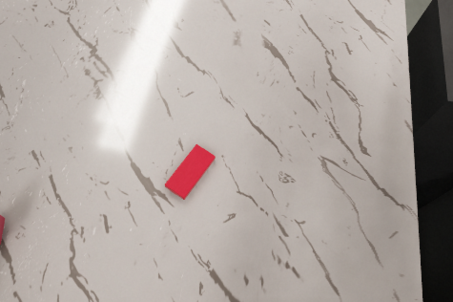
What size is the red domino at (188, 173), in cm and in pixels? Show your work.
Physical size ≈ 4.5 cm
Edge pixels: (173, 193), (206, 150)
Size in the image = √((206 − 173)² + (193 − 150)²) = 54 px
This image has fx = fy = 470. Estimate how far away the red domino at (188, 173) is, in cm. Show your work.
Distance = focal length × physical size / size in the image = 470 × 4.5 / 54 = 39.2 cm
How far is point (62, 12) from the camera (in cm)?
43.7
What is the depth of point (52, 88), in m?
0.402
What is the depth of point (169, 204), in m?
0.373
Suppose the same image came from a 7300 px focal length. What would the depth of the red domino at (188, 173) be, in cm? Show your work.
Distance = focal length × physical size / size in the image = 7300 × 4.5 / 54 = 608.3 cm
